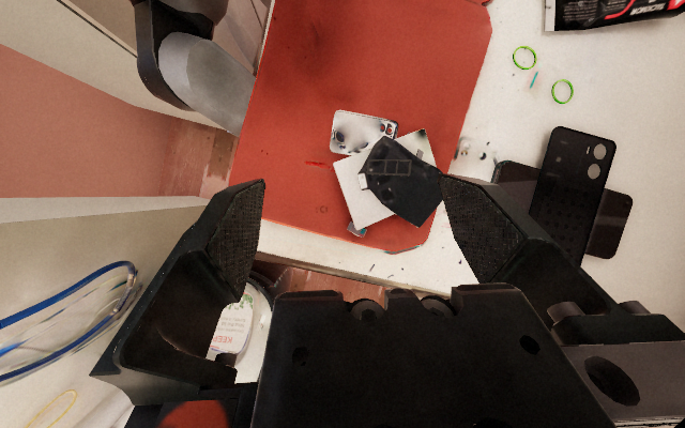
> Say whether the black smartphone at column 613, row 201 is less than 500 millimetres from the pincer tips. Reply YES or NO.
YES
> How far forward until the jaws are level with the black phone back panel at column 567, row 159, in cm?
10 centimetres
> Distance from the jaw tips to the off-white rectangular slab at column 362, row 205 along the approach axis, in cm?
6 centimetres
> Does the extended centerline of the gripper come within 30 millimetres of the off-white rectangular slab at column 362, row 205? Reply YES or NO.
NO
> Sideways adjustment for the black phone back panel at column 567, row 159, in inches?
Right by 9 inches
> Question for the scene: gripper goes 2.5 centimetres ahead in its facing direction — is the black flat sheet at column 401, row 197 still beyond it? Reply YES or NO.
YES
